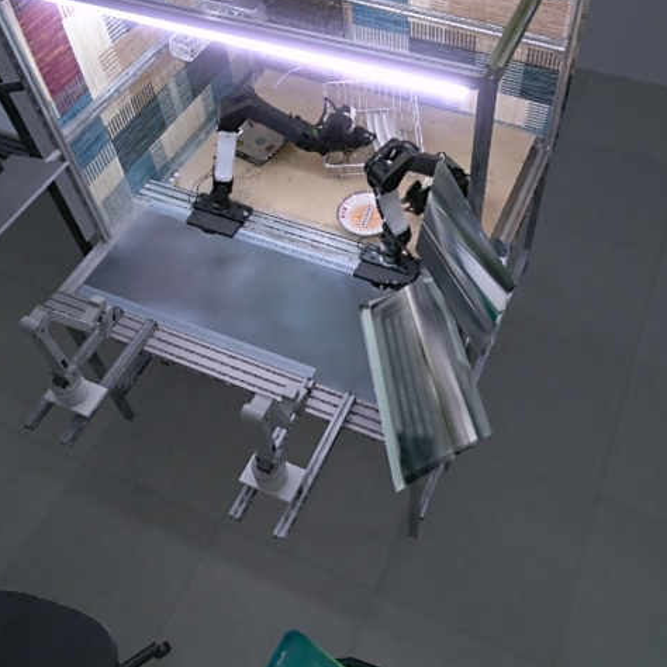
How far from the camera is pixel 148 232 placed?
2.390 metres

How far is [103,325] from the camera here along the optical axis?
1.992 m

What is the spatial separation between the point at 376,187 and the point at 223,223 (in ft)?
2.103

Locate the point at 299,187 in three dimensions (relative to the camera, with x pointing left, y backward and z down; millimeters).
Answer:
(117, -2459, -498)

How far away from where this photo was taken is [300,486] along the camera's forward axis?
5.972ft

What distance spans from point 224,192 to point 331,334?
0.594 meters

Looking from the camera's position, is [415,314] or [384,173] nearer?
[415,314]

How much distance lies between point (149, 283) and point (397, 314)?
928 millimetres

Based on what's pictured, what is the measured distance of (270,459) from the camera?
170.3 cm

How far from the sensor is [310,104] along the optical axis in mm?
2709

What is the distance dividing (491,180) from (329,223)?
574 mm

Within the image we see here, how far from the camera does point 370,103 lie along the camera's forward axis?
8.823 feet

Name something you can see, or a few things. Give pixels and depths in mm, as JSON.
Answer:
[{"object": "rectangular panel", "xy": [431, 413], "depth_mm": 1525}]

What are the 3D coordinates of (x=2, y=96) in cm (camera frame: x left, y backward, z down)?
(89.8, -198.3, -64.4)

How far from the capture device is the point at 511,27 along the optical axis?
4.248ft

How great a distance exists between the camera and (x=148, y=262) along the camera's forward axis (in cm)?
231.7

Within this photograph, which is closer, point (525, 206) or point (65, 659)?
point (65, 659)

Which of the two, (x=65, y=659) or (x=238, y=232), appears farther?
(x=238, y=232)
